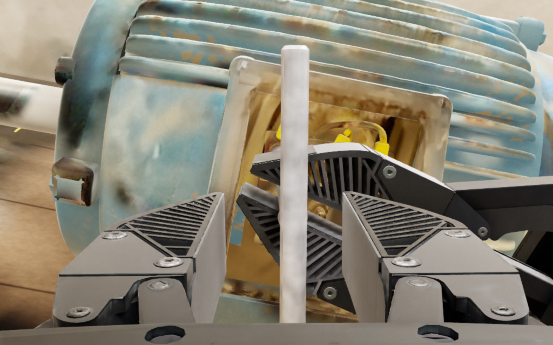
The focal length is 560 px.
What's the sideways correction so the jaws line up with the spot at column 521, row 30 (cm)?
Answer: Best guess: 19.7 centimeters to the right.
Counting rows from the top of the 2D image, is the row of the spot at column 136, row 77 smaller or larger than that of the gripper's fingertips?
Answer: The row number is smaller for the spot at column 136, row 77.
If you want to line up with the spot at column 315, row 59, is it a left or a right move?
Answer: The spot at column 315, row 59? right.
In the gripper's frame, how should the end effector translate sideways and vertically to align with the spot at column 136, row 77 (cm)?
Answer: Move 9.2 centimeters to the left and 4.8 centimeters up.
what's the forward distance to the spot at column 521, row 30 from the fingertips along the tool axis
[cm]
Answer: 29.5 centimeters forward.
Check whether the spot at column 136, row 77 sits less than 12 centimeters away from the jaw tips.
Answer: No
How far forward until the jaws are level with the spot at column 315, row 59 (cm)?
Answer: Approx. 22.1 centimeters.
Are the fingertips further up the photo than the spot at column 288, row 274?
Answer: Yes.
